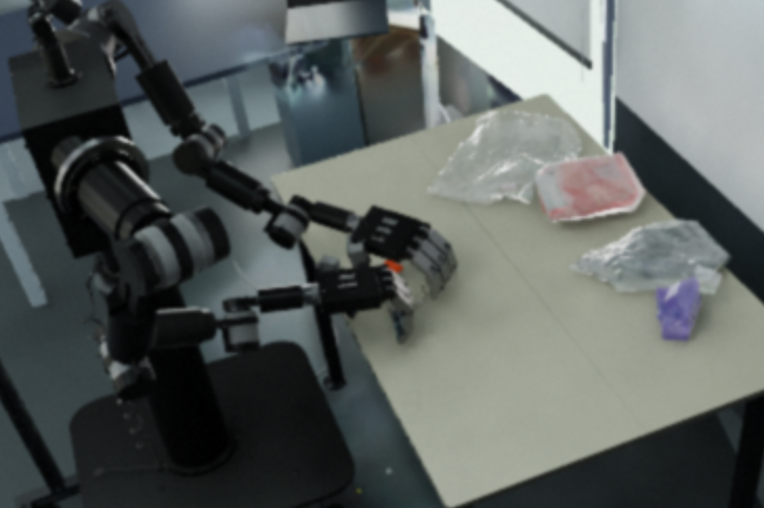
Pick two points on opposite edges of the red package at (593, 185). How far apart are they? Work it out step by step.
Real size ≈ 23.0 cm
Endpoints: (539, 195), (637, 178)
Apparent size = √((637 − 539)² + (195 − 178)²) = 99 px
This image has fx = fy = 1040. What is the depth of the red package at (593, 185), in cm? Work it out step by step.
Distance = focal length × real size ÷ apparent size = 1040 × 23.0 ÷ 99 = 241.6 cm
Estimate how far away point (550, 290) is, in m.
2.268
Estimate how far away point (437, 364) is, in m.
2.142
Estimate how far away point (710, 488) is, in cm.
278.7
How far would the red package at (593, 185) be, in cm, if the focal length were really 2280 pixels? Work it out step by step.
Distance = focal length × real size ÷ apparent size = 2280 × 23.0 ÷ 99 = 529.7 cm
